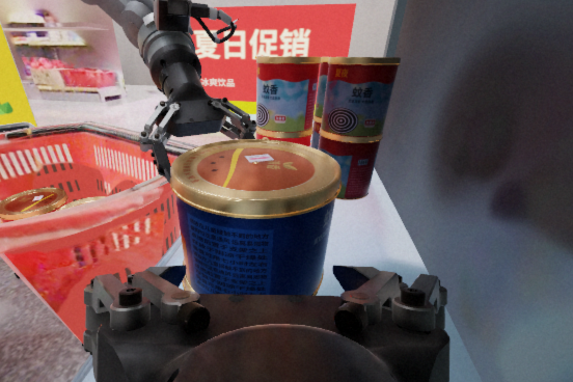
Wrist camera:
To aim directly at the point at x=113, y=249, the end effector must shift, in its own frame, down.
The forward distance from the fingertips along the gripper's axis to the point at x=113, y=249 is 8.7 inches.
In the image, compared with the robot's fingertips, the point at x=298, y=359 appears lower.
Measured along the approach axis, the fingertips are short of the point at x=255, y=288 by 0.4 inches.
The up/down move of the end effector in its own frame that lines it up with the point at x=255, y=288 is 0.7 inches down.
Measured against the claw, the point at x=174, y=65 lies left.
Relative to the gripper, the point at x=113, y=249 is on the left.
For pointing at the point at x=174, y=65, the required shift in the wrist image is up.
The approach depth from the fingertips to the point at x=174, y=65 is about 5.7 inches.
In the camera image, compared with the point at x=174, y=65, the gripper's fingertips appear lower.
